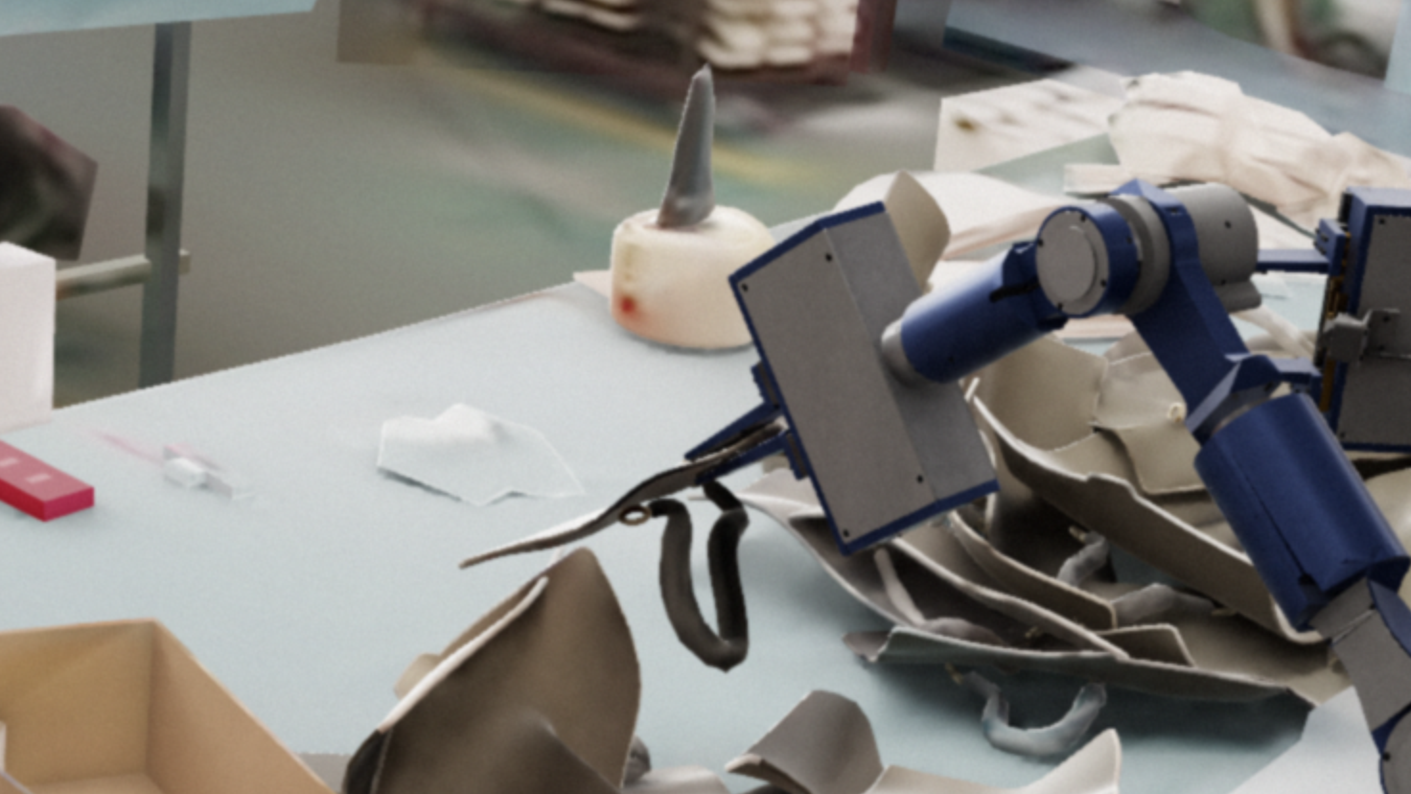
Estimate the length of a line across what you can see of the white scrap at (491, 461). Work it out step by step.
Real span ≈ 16.4 cm
Endpoints: (385, 423), (580, 494)
Apparent span = √((580 - 385)² + (494 - 423)²) = 208 px
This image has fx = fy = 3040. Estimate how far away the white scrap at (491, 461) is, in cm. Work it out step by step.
Distance from the camera = focal length · real span / apparent span = 3040 · 16.4 / 208 = 239.7 cm
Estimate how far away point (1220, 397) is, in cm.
134.7
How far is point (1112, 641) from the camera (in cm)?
208.8
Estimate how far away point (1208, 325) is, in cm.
135.6
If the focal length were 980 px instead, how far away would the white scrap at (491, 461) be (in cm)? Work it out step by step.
Distance from the camera = focal length · real span / apparent span = 980 · 16.4 / 208 = 77.3 cm
